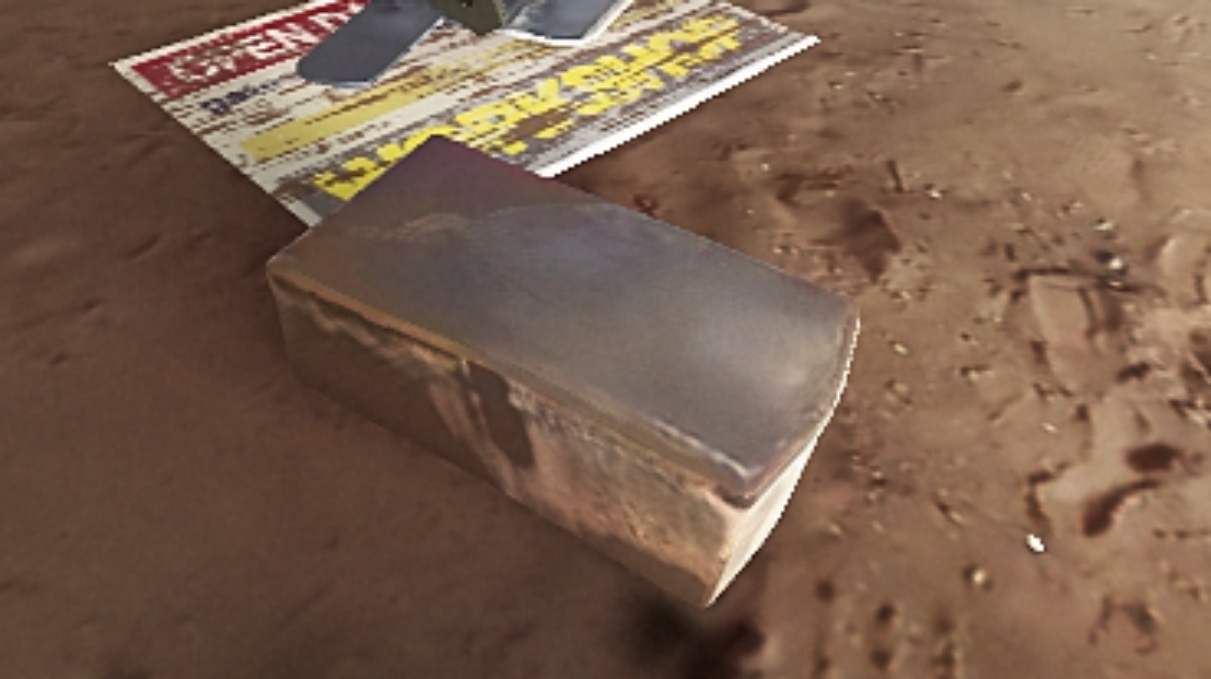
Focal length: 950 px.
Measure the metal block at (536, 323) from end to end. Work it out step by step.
Actual size: about 23.3 cm
Endpoints: (332, 212), (802, 468)
Size in pixels = sqrt((802 - 332)^2 + (468 - 212)^2) = 535 px
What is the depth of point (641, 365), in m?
0.378
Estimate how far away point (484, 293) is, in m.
0.405
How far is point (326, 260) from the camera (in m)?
0.415
